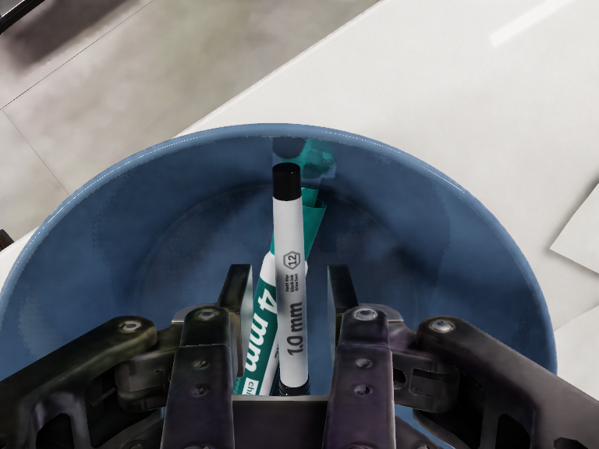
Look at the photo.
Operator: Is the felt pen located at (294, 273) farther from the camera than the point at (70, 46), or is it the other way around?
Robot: the point at (70, 46)
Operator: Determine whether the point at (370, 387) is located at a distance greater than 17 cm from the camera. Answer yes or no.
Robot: no
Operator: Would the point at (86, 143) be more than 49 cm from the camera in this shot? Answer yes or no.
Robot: yes
